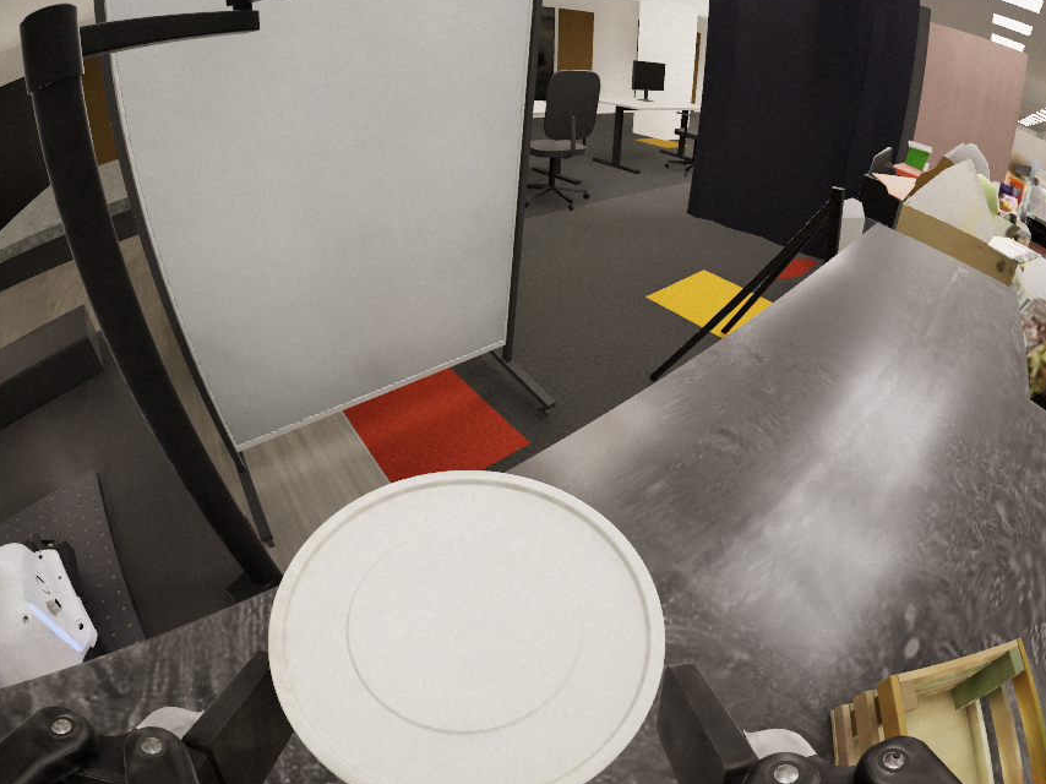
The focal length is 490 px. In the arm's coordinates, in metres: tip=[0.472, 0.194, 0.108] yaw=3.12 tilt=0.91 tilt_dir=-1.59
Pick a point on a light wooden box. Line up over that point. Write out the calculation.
Light wooden box: pixel (925, 692)
Spot straight below the gripper: (481, 702)
Offset right in the image ≈ 0.249 m
Offset up in the image ≈ -0.027 m (measured in the arm's xy plane; from this camera angle, the point appears above the landing spot)
Image right, in the arm's axes = (cos(yaw), sin(yaw)) = (cos(3.12), sin(3.12)) = (-1.000, 0.022)
Image up, in the arm's axes = (-sin(yaw), cos(yaw)) = (-0.022, -1.000)
Move = offset right × image right + offset up × image up = 0.249 × (-1.000, 0.022) + (-0.027) × (-0.022, -1.000) = (-0.248, 0.032) m
Goal = tip + move = (0.472, 0.194) + (-0.248, 0.032) = (0.224, 0.226) m
Distance to move = √((-0.248)² + 0.032²) = 0.250 m
Lined up before moving (within 0.02 m)? 0.250 ≥ 0.02, so no
